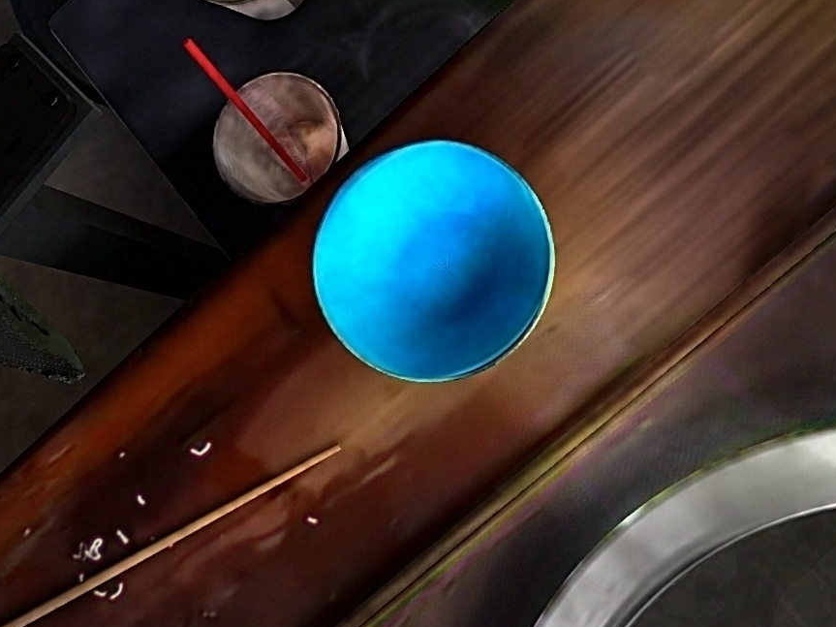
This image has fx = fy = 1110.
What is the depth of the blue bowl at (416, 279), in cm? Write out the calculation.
Physical size ≈ 12.1 cm
Edges: (345, 347), (519, 174)
Size in pixels = √((519 - 345)² + (347 - 174)²) = 245 px
Depth = focal length · physical size / size in pixels = 1110 · 12.1 / 245 = 54.8 cm
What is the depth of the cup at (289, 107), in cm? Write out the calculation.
Physical size ≈ 8.5 cm
Edges: (214, 128), (331, 96)
Size in pixels = √((331 - 214)² + (128 - 96)²) = 121 px
Depth = focal length · physical size / size in pixels = 1110 · 8.5 / 121 = 78.0 cm
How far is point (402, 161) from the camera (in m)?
0.571
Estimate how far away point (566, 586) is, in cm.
52.5
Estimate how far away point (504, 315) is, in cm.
56.4
